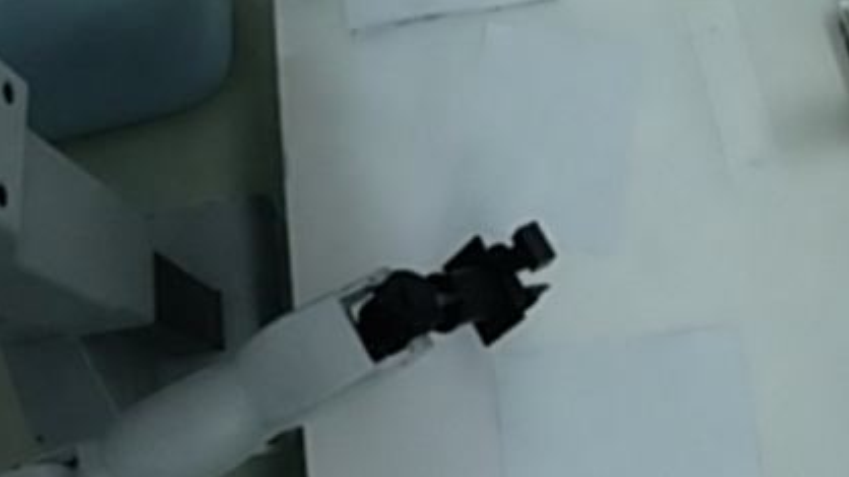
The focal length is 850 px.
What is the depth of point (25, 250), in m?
0.94
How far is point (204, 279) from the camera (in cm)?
167.0
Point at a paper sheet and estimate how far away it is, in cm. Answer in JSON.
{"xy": [531, 159], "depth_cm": 106.6}
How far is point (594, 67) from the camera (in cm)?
108.3
